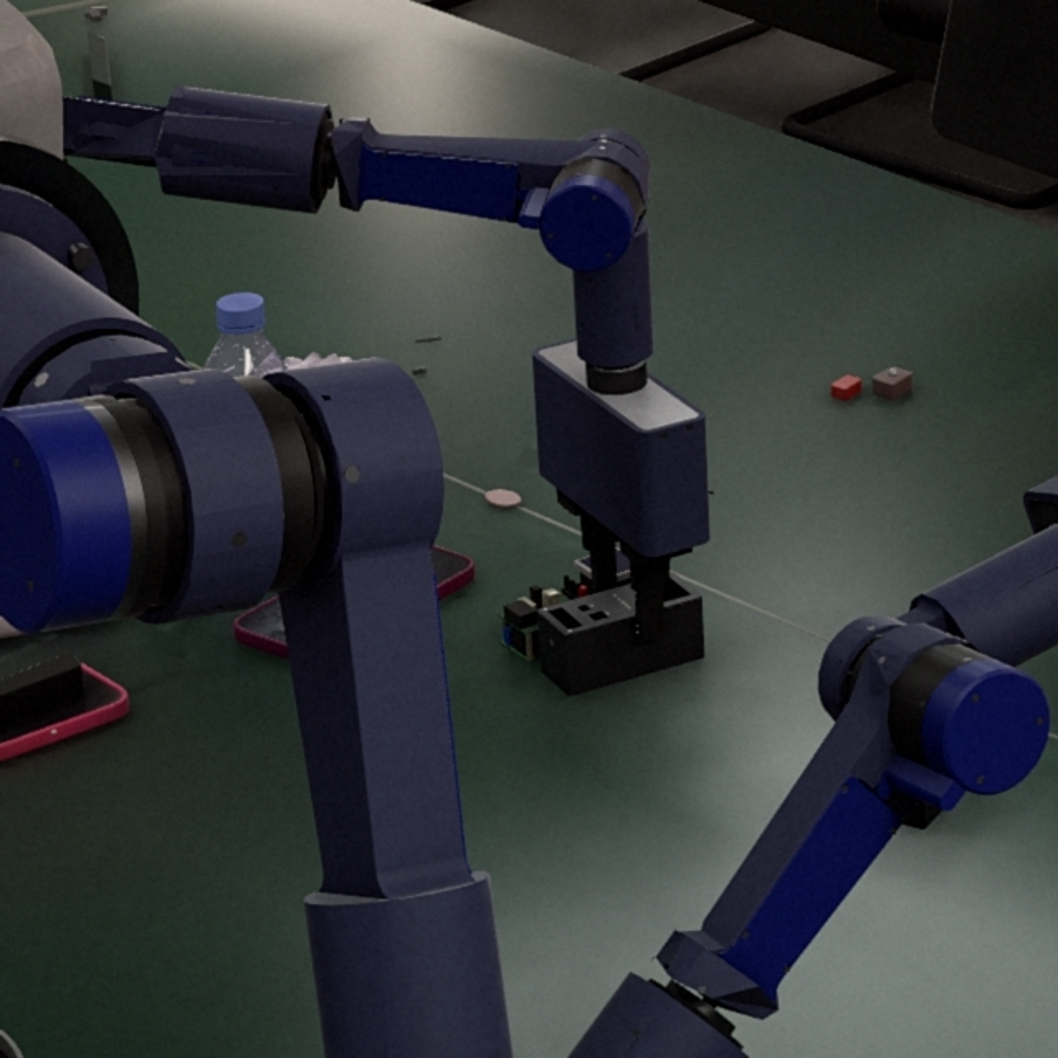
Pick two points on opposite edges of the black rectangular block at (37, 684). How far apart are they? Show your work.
Physical size ≈ 2.5 cm
Edges: (31, 668), (45, 705)
Size in pixels = √((45 - 31)² + (705 - 668)²) = 40 px
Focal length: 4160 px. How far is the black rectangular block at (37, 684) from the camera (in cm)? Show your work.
Depth = focal length × physical size / size in pixels = 4160 × 2.5 / 40 = 260.0 cm
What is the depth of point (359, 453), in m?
1.573
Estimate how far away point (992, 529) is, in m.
2.742
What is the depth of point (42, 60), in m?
1.773
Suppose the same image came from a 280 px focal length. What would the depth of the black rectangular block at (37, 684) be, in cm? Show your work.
Depth = focal length × physical size / size in pixels = 280 × 2.5 / 40 = 17.5 cm
